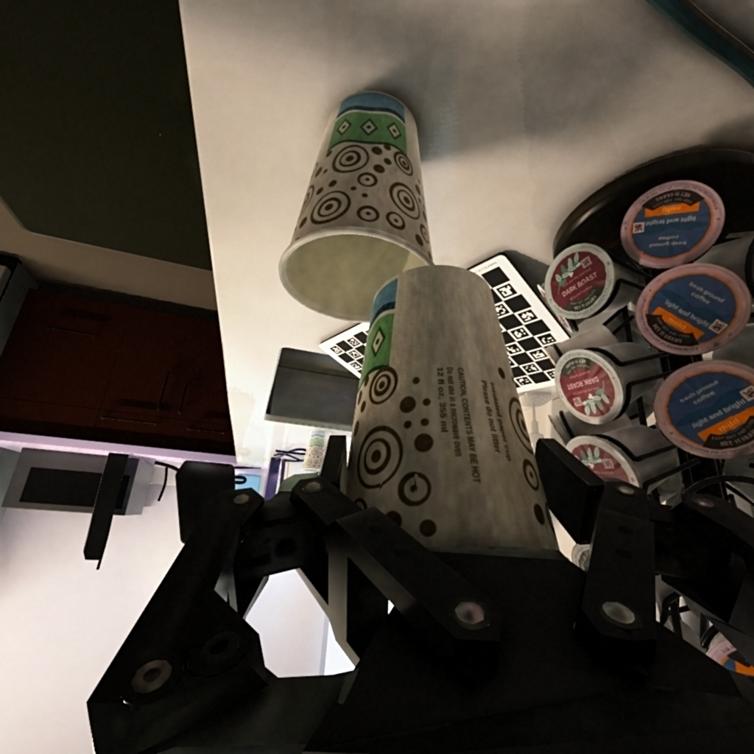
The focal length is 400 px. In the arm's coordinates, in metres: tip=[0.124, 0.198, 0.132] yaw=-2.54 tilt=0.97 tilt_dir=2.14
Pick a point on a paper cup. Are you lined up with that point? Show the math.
Paper cup: pixel (352, 202)
Going straight down, the gripper lands at: (437, 325)
Gap right in the image ≈ -0.046 m
Gap up in the image ≈ 0.017 m
Image right, in the arm's axes = (cos(yaw), sin(yaw)) = (cos(-2.54), sin(-2.54)) = (-0.824, -0.566)
Image up, in the arm's axes = (-sin(yaw), cos(yaw)) = (0.566, -0.824)
Move = gap right × image right + gap up × image up = -0.046 × (-0.824, -0.566) + 0.017 × (0.566, -0.824) = (0.048, 0.012) m
New position = tip + move = (0.124, 0.198) + (0.048, 0.012) = (0.172, 0.210) m
Length of the move = √(0.048² + 0.012²) = 0.049 m
Lined up (within 0.02 m)? 0.049 ≥ 0.02, so no
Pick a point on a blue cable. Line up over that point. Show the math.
Blue cable: pixel (713, 38)
Going straight down, the gripper lands at: (437, 325)
Gap right in the image ≈ 0.120 m
Gap up in the image ≈ 0.052 m
Image right, in the arm's axes = (cos(yaw), sin(yaw)) = (cos(-2.54), sin(-2.54)) = (-0.824, -0.566)
Image up, in the arm's axes = (-sin(yaw), cos(yaw)) = (0.566, -0.824)
Move = gap right × image right + gap up × image up = 0.120 × (-0.824, -0.566) + 0.052 × (0.566, -0.824) = (-0.069, -0.111) m
New position = tip + move = (0.124, 0.198) + (-0.069, -0.111) = (0.055, 0.087) m
Length of the move = √((-0.069)² + (-0.111)²) = 0.131 m
Already lined up (within 0.02 m)? 0.131 ≥ 0.02, so no
